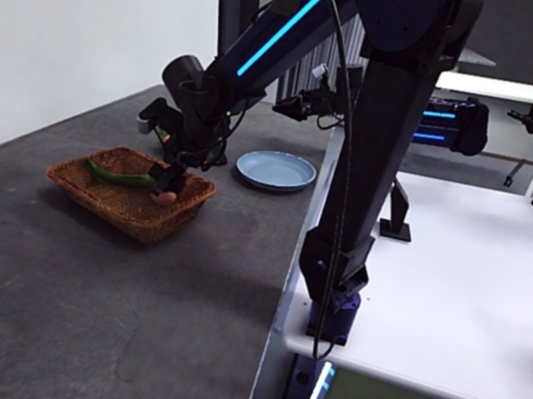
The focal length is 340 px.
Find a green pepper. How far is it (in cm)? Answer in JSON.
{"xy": [136, 180], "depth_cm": 70.2}
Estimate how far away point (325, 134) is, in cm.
117.5
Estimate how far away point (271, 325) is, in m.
0.49
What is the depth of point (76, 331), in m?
0.45
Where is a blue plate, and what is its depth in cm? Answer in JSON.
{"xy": [282, 168], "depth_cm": 90.4}
